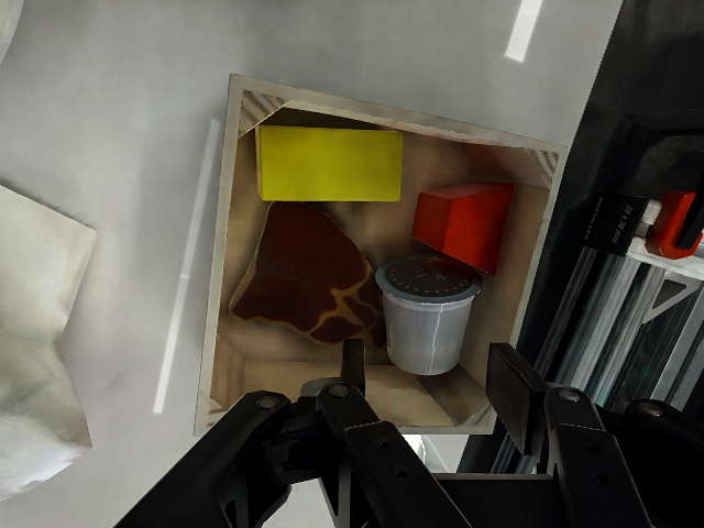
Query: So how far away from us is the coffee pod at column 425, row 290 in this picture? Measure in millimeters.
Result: That's 194 millimeters.
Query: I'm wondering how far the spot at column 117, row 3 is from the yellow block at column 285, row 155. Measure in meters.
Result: My estimate is 0.093 meters.
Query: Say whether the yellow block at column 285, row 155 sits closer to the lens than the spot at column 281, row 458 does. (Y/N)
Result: N
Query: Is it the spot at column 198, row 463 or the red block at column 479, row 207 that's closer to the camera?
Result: The spot at column 198, row 463 is nearer.
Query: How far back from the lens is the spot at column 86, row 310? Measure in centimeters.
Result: 20.5 centimeters from the camera.
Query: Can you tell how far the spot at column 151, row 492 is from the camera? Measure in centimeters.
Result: Close to 8.0 centimeters.
